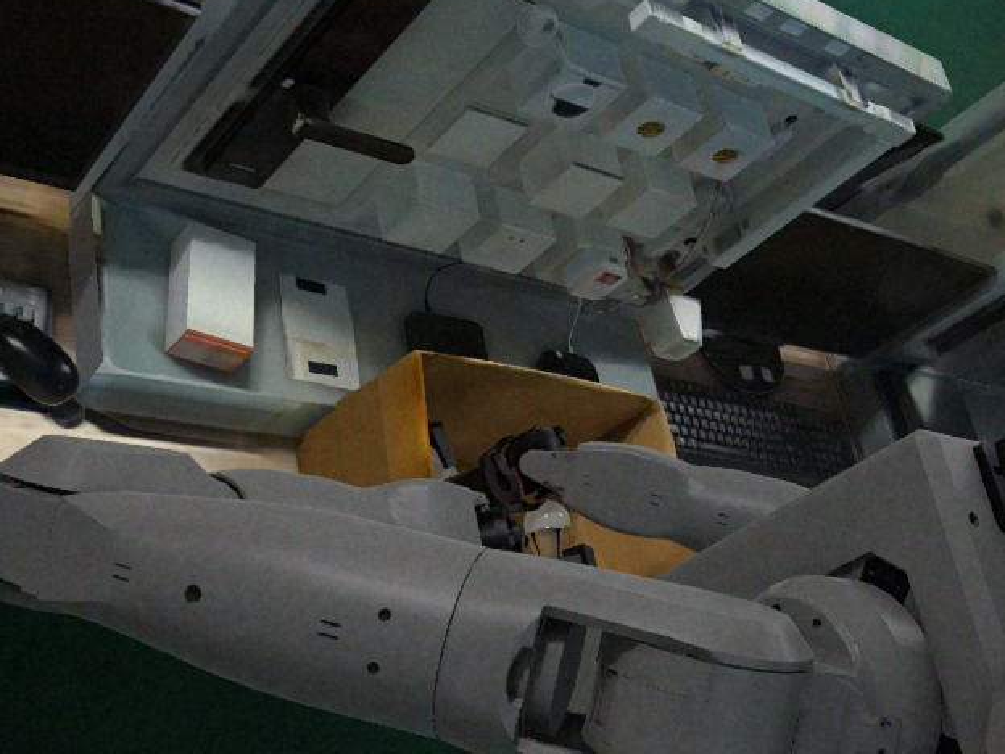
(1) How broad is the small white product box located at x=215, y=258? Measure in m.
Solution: 0.09 m
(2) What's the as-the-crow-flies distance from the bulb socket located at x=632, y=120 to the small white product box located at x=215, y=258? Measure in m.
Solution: 0.49 m
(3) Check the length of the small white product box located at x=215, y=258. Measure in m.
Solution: 0.16 m
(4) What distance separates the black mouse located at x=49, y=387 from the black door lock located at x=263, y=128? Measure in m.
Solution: 0.35 m
